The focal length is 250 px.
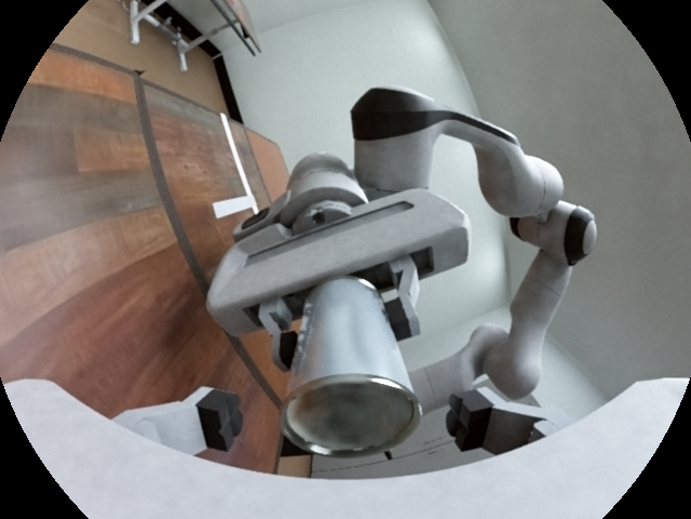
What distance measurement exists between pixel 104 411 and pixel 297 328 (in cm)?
50.9

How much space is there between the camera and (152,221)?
23.1 cm

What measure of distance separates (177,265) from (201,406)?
0.26 meters

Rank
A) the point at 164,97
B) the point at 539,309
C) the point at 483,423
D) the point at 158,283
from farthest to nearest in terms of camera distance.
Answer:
the point at 539,309 → the point at 164,97 → the point at 158,283 → the point at 483,423

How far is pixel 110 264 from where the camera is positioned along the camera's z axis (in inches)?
6.26

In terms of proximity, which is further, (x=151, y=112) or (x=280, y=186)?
(x=280, y=186)

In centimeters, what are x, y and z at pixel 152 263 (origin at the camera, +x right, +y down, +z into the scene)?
(-21.0, 0.4, 21.8)

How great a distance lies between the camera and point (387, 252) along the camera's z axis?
151 mm

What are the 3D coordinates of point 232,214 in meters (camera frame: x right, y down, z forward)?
(-0.220, -0.087, 0.451)

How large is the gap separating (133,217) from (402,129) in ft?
0.97

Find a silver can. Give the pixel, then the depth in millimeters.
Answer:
[347, 418], 81 millimeters

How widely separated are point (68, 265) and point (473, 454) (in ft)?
6.74

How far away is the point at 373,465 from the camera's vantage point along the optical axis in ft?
4.66

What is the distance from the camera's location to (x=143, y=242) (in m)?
0.21

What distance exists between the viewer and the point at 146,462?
2.3cm

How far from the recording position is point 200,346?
253 millimetres

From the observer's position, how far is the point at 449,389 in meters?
0.45

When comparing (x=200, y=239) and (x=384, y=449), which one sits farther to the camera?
(x=200, y=239)
